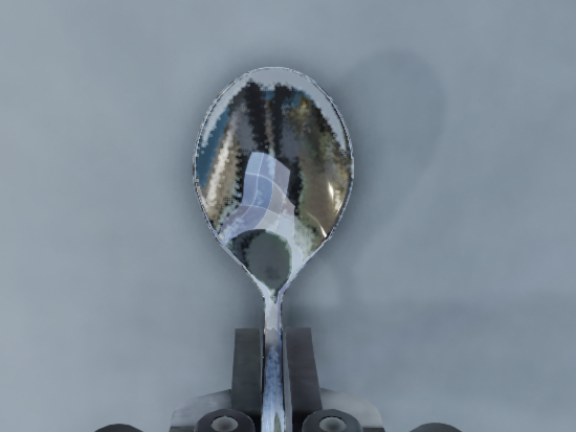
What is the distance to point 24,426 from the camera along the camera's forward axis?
0.712 feet

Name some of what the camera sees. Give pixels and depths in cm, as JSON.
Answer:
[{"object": "silver spoon", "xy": [265, 165], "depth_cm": 17.5}]

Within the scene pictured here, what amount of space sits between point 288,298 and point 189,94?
0.06 metres

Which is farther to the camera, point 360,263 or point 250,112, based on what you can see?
point 360,263

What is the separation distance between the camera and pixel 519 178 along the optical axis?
0.19m

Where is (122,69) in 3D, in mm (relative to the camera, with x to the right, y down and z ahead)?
(-40, -36, 181)

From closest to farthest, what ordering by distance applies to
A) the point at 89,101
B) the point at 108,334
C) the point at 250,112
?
1. the point at 250,112
2. the point at 89,101
3. the point at 108,334

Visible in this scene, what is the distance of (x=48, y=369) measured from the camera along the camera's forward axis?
0.21 metres

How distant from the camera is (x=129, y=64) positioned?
0.591 ft

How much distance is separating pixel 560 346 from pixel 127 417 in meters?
0.12

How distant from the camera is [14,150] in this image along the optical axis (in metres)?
0.19

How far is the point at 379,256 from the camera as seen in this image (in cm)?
20.0

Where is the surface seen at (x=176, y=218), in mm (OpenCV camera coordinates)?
(-29, 1, 195)

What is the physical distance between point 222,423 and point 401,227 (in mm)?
75

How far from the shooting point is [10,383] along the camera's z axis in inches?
8.34

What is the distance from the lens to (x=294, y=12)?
0.580 feet

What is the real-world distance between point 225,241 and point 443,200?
58 mm

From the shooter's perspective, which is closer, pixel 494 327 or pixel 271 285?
pixel 271 285
